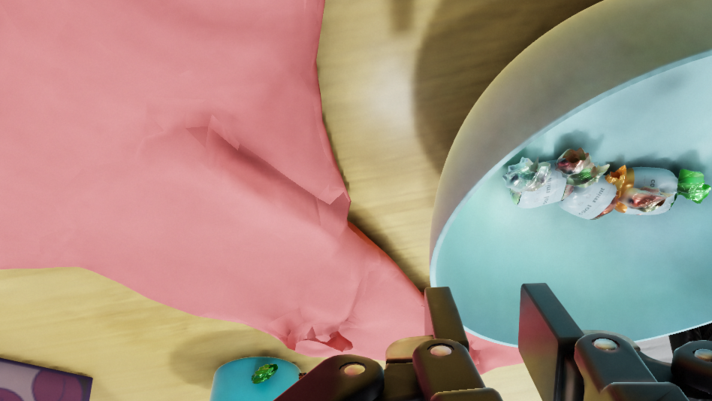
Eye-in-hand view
> pointing line of jaws within 4.8 cm of the mint at (592, 206)
Answer yes or no.
No.
> What 3D move, in the hand's own frame, puts the fingertips on the spot at (504, 6) in centimetres?
1.3 cm to the right, then 8.4 cm up, then 6.3 cm forward.
> Fingertips to the spot at (490, 348), what's the distance in centimetres?
25.3 cm.
